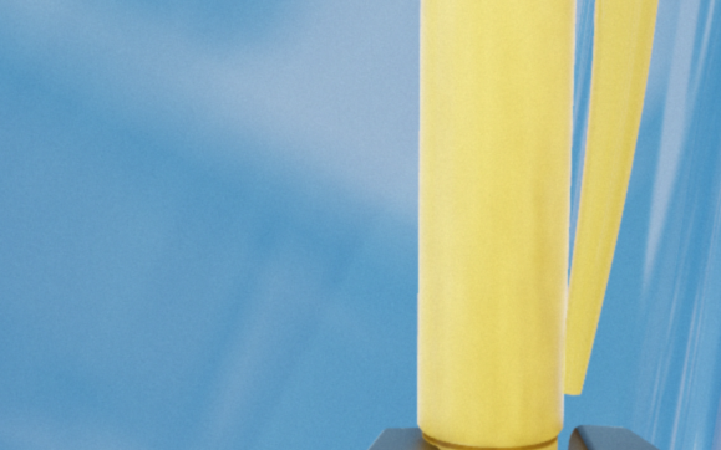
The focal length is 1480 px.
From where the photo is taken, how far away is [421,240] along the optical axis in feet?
0.34

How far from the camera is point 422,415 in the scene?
0.342ft

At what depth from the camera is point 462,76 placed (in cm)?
9.8

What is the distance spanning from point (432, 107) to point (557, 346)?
0.73 inches

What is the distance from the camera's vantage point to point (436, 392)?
0.336 ft

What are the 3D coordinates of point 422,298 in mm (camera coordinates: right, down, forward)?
(4, 5, 103)

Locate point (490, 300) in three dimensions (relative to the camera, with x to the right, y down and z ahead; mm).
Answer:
(9, 5, 100)

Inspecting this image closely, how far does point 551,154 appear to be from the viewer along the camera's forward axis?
0.10m

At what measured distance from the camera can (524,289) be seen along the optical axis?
10.0cm

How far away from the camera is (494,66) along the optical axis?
97 millimetres

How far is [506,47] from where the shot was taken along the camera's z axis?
0.10 meters

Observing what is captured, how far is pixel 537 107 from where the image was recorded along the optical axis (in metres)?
0.10

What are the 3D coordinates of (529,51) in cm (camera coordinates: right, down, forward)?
(1.1, -1.1, 9.8)
